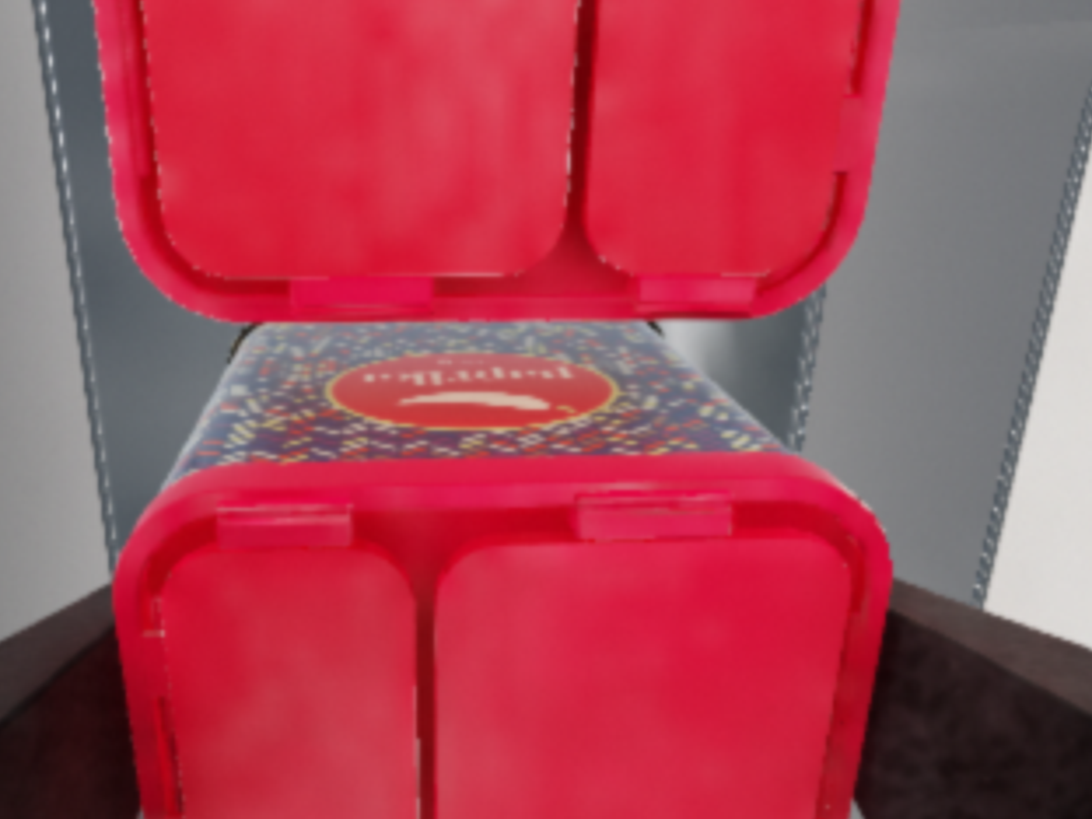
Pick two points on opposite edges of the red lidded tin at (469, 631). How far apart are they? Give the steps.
Real size ≈ 6.6 cm
Edge pixels: (115, 631), (882, 631)
Size in pixels = 882 - 115 = 767 px
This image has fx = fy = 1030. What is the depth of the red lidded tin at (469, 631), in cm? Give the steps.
Distance = focal length × real size / size in pixels = 1030 × 6.6 / 767 = 8.9 cm
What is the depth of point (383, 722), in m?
0.09
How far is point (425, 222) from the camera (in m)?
0.09
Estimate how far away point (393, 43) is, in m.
0.08
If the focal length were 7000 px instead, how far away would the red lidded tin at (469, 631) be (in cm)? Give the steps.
Distance = focal length × real size / size in pixels = 7000 × 6.6 / 767 = 60.2 cm
